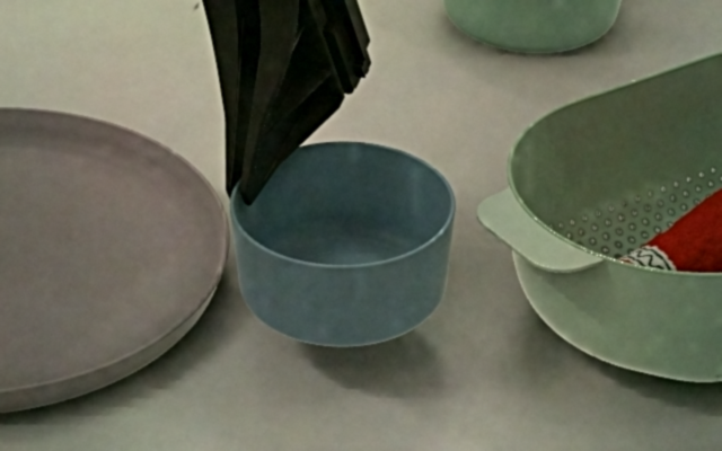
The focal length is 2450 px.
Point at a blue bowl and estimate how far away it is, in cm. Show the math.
Pixel: (372, 266)
Edges: (234, 243), (450, 243)
Size in the image = 450 - 234 = 216 px
Actual size ≈ 10.7 cm
Distance = focal length * actual size / size in the image = 2450 * 10.7 / 216 = 121.4 cm
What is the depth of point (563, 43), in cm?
152.5
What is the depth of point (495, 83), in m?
1.503
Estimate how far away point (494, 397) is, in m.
1.246
